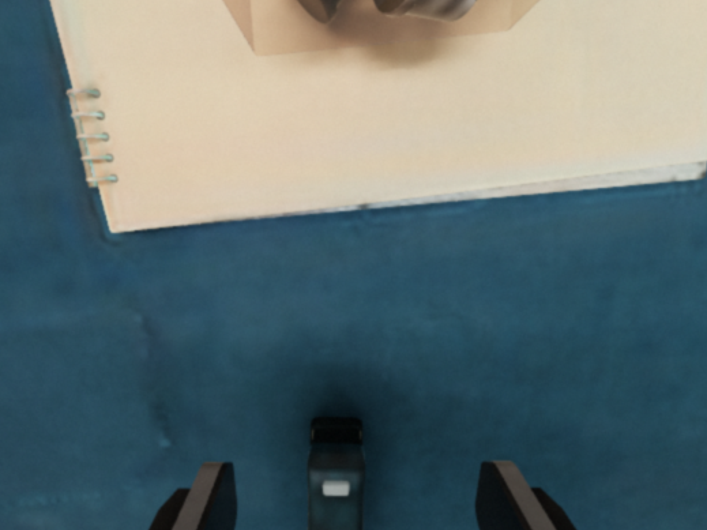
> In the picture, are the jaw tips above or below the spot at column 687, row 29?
below
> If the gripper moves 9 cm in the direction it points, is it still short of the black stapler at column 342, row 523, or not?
no
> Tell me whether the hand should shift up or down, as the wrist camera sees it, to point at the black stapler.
down
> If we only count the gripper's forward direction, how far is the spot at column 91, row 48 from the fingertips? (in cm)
10 cm
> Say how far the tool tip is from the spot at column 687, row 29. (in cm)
22 cm
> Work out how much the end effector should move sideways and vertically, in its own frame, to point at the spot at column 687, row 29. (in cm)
15 cm right, 14 cm up
